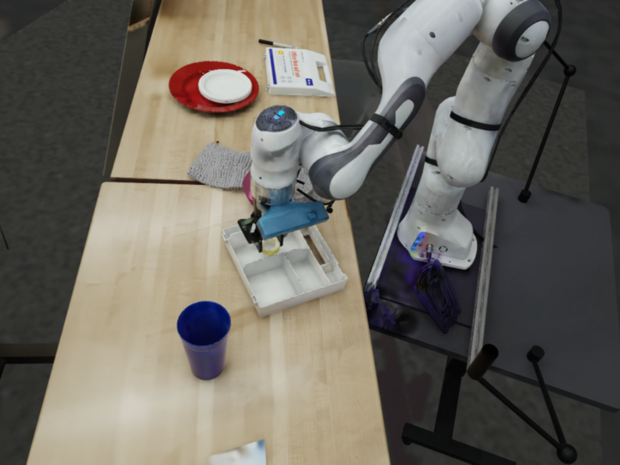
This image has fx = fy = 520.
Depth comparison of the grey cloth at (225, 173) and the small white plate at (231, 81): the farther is the small white plate.
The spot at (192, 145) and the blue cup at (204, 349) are 70 centimeters apart.
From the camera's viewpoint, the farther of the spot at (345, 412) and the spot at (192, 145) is the spot at (192, 145).
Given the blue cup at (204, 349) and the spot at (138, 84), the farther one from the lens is the spot at (138, 84).
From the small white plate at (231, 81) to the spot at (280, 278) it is 73 centimeters.
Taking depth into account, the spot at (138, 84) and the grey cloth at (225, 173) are 47 centimeters apart.
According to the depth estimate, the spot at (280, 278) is 115 centimeters from the camera.
